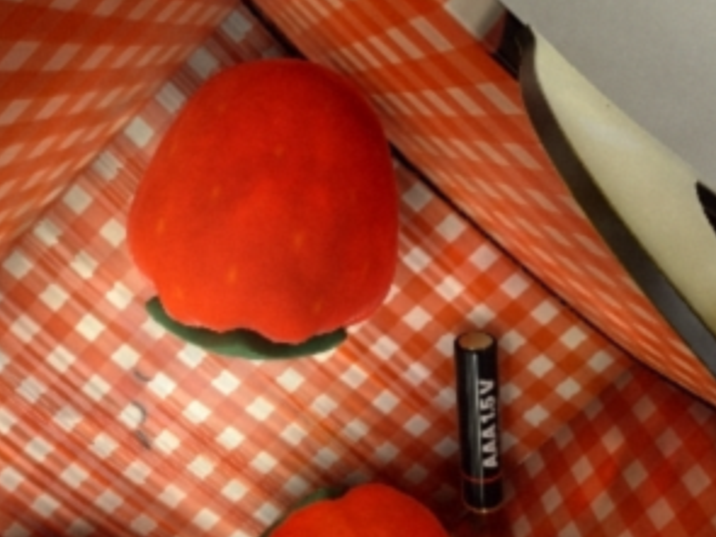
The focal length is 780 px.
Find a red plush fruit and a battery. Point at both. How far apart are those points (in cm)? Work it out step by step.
Red plush fruit: pixel (263, 176), depth ≈ 12.2 cm
Battery: pixel (476, 489), depth ≈ 18.4 cm
Difference across the image ≈ 8.4 cm
Depth difference = 18.4 − 12.2 = 6.2 cm
Total distance = √(difference across the image² + depth difference²) = √(8.4² + 6.2²) = 10.4 cm
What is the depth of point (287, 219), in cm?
12.1
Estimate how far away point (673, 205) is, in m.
0.064
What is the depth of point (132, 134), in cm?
16.8
